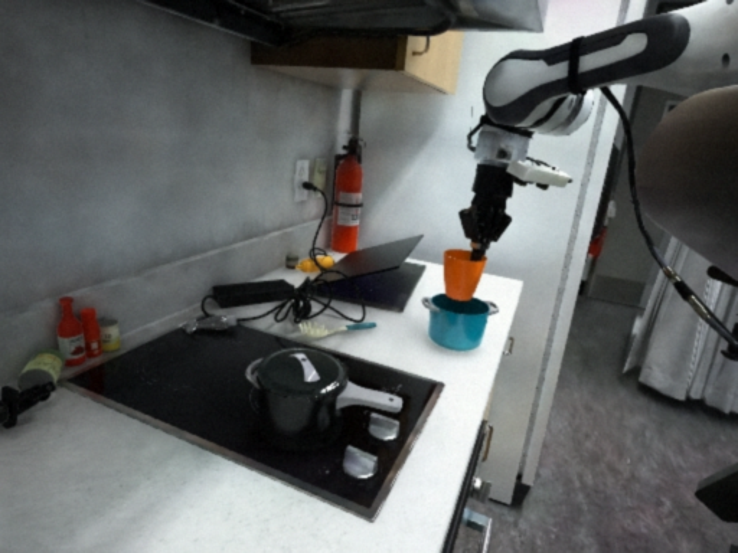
| the orange cup near (464, 275) - width | 2.7 inches. |
| the black power adapter near (263, 294) range from camera | 37.9 inches. |
